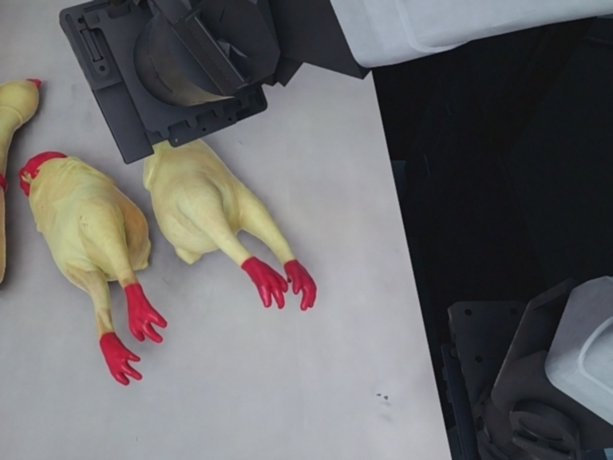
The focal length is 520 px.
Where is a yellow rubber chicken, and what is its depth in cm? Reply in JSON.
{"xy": [213, 211], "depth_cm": 40.3}
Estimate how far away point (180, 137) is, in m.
0.352
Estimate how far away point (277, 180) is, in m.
0.537
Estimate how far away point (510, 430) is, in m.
0.349
